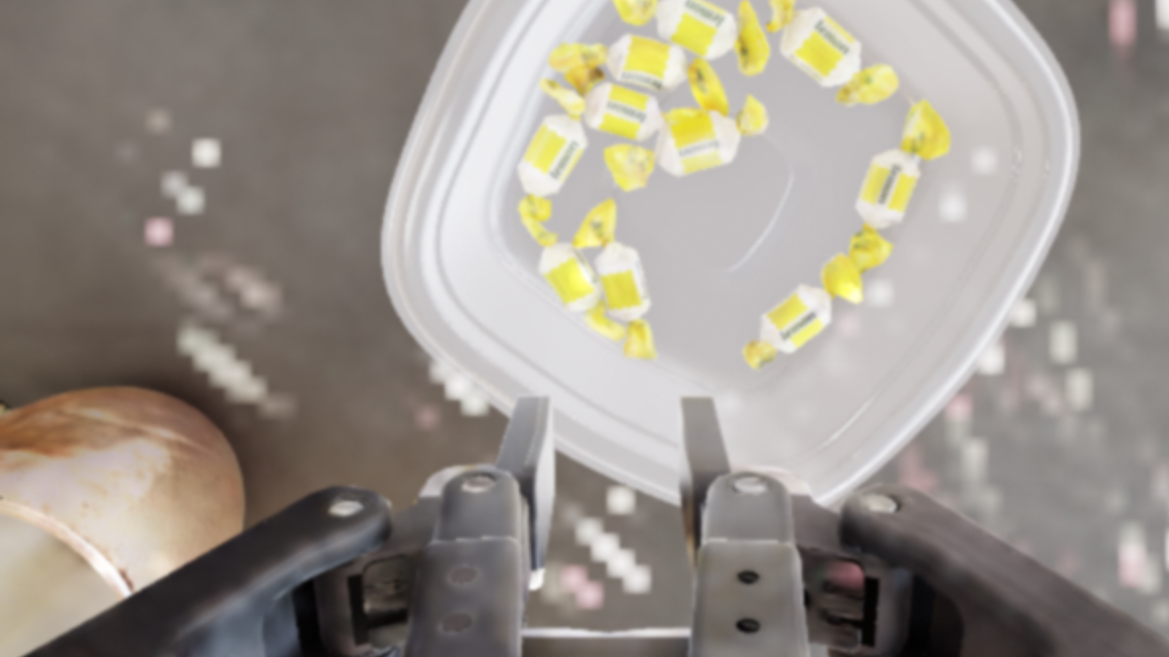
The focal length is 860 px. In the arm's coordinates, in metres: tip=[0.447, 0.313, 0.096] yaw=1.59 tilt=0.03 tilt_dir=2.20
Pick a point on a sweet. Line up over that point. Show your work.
Sweet: at (621, 298)
Where the gripper would land: (614, 292)
Error right in the image ≈ 0.002 m
Error up in the image ≈ -0.002 m
Image right, in the arm's axes = (cos(yaw), sin(yaw)) = (cos(1.59), sin(1.59)) = (-0.019, 1.000)
Image up, in the arm's axes = (-sin(yaw), cos(yaw)) = (-1.000, -0.019)
Move = error right * image right + error up * image up = 0.002 * (-0.019, 1.000) + (-0.002) * (-1.000, -0.019) = (0.002, 0.002) m
Goal = tip + move = (0.447, 0.313) + (0.002, 0.002) = (0.449, 0.315) m
Distance to move = sqrt(0.002^2 + 0.002^2) = 0.003 m
Lined up already (within 0.02 m)? 0.003 < 0.02, so yes
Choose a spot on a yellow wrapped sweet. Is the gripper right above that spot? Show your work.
Yellow wrapped sweet: at (822, 58)
Where the gripper would land: (614, 292)
Error right in the image ≈ 0.065 m
Error up in the image ≈ 0.075 m
Image right, in the arm's axes = (cos(yaw), sin(yaw)) = (cos(1.59), sin(1.59)) = (-0.019, 1.000)
Image up, in the arm's axes = (-sin(yaw), cos(yaw)) = (-1.000, -0.019)
Move = error right * image right + error up * image up = 0.065 * (-0.019, 1.000) + 0.075 * (-1.000, -0.019) = (-0.076, 0.064) m
Goal = tip + move = (0.447, 0.313) + (-0.076, 0.064) = (0.371, 0.377) m
Distance to move = sqrt((-0.076)^2 + 0.064^2) = 0.099 m
Lined up (within 0.02 m)? 0.099 >= 0.02, so no
